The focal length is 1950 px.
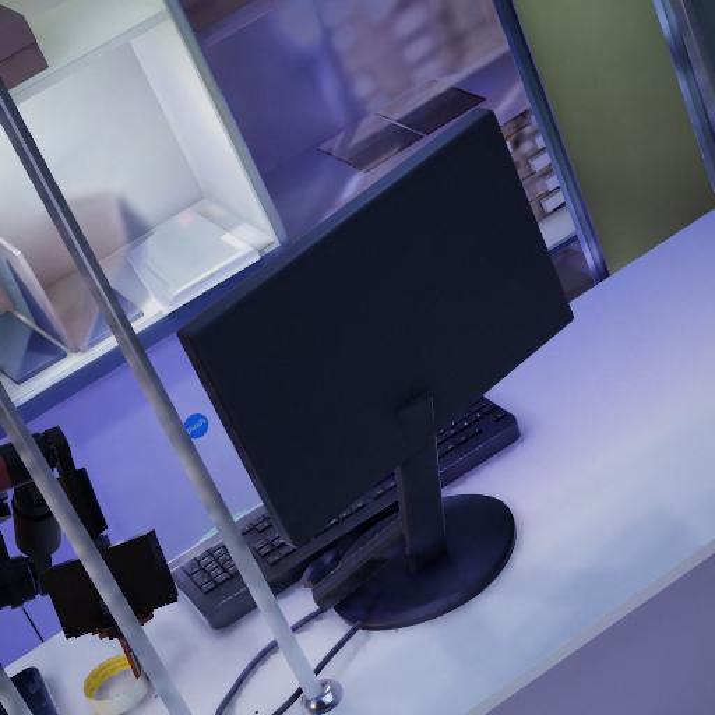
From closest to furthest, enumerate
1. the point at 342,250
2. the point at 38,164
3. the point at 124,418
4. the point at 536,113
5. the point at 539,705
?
the point at 38,164 → the point at 342,250 → the point at 539,705 → the point at 536,113 → the point at 124,418

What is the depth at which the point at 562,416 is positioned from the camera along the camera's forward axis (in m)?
2.524

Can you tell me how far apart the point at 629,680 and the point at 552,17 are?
1148 millimetres

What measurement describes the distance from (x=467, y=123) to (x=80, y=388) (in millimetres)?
1604

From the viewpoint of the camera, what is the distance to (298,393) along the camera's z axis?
207.8 cm

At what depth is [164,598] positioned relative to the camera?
7.684 feet

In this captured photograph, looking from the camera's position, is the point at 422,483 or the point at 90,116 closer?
the point at 422,483

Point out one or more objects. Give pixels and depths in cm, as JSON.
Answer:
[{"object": "dark cable", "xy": [246, 671], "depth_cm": 231.7}, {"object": "tape roll", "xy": [112, 705], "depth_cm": 234.7}, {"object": "white rectangular slab", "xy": [214, 252], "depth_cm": 373.0}, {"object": "thin upright panel", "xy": [17, 268], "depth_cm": 359.3}, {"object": "monitor", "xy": [366, 355], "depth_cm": 212.3}, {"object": "metal bars", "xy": [175, 430], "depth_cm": 203.0}]

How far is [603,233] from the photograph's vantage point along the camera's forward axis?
320.0 centimetres

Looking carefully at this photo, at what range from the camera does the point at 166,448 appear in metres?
3.718

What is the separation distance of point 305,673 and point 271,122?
79.44 inches

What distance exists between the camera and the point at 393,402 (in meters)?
2.158

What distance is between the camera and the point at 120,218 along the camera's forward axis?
3.941m

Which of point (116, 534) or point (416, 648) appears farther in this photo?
point (116, 534)

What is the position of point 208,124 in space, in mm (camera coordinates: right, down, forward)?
(-280, -438, 3666)

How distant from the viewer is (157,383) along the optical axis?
2005mm

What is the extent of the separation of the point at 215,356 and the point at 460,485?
0.575m

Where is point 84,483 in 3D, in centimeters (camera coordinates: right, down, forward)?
(-33.0, 15.3, 235.5)
